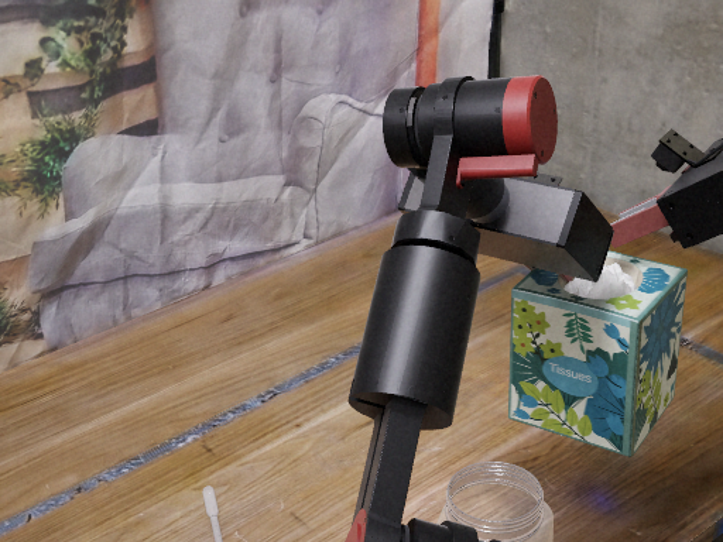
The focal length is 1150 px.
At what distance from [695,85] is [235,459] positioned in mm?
801

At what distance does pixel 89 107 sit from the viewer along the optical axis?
133.2cm

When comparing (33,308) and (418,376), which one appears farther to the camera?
(33,308)

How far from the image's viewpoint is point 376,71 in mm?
1637

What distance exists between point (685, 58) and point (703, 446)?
57.8 cm

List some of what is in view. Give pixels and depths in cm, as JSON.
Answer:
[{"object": "translucent pipette", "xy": [213, 515], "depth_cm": 113.7}, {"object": "green floral tissue box", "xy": [585, 359], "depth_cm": 93.9}]

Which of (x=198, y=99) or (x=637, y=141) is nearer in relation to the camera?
(x=198, y=99)

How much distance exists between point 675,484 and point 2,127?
2.667 ft

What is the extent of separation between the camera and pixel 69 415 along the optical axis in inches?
51.83

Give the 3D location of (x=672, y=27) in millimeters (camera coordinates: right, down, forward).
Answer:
(417, -326, 1547)

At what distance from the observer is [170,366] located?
1.400 m

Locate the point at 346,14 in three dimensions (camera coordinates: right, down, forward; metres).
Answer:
(-0.020, -0.345, 1.552)

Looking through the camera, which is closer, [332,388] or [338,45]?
[332,388]

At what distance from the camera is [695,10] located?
4.957ft

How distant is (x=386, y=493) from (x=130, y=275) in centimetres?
95.0

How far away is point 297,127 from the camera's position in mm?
1572

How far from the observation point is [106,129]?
1.373m

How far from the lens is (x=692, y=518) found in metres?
1.118
